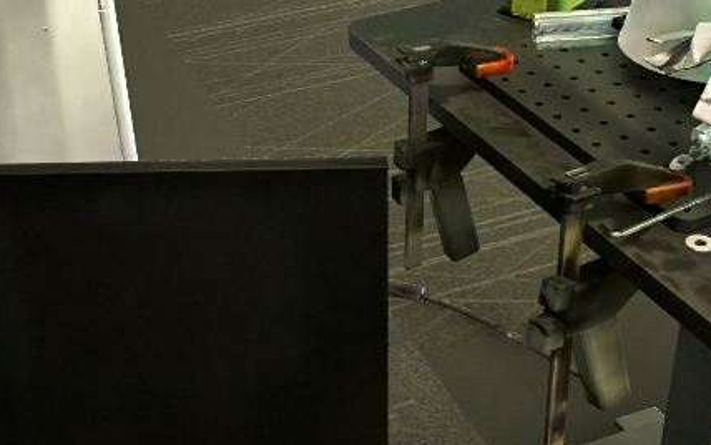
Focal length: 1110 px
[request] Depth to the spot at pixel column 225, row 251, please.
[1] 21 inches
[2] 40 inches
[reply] [2]
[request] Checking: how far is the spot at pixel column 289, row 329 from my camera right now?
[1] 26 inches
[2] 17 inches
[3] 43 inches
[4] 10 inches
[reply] [3]
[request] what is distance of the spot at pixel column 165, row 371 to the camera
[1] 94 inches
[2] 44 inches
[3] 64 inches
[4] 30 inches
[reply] [2]
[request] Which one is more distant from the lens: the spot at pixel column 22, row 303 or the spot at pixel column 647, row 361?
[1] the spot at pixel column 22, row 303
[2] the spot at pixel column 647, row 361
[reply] [2]
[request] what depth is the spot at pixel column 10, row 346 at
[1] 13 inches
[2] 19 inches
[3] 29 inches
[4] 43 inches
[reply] [4]
